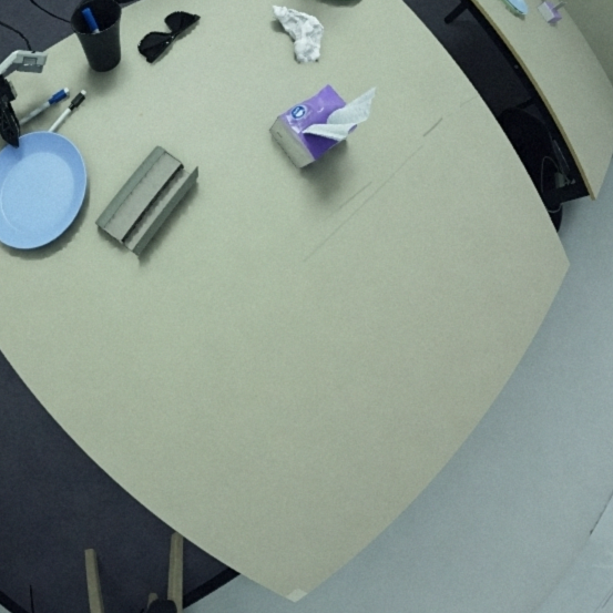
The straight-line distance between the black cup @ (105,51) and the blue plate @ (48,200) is twenty-five centimetres.
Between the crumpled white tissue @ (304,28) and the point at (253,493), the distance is eighty-four centimetres.
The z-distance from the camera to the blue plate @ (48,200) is forty-two centimetres.
